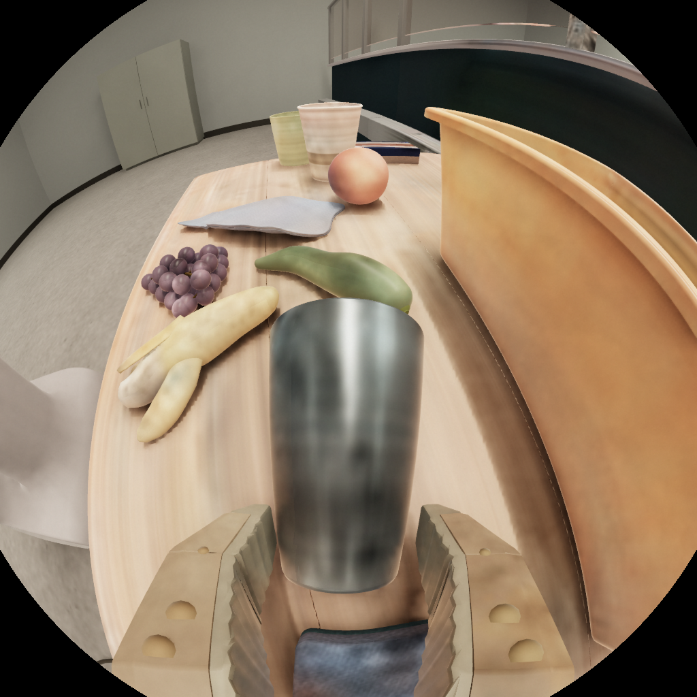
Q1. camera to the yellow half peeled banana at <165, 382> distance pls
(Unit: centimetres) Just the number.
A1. 14.1

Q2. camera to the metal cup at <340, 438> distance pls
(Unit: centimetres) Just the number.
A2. 8.4

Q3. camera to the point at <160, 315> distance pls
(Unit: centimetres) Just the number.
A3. 19.8

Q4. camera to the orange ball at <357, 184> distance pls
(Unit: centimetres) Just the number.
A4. 25.5

